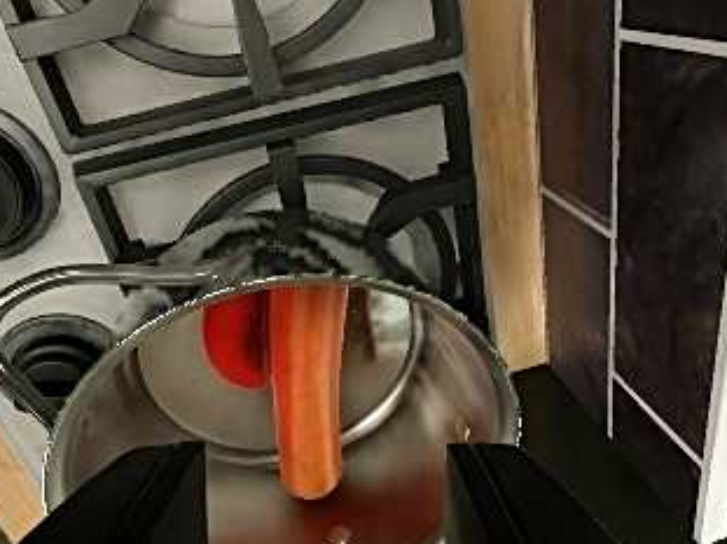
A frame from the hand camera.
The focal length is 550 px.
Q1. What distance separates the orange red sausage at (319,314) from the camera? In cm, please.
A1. 17.0

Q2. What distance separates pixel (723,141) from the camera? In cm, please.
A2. 13.5

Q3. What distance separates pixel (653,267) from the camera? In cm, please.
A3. 17.9

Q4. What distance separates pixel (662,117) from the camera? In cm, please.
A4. 15.3

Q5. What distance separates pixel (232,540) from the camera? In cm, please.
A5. 19.9

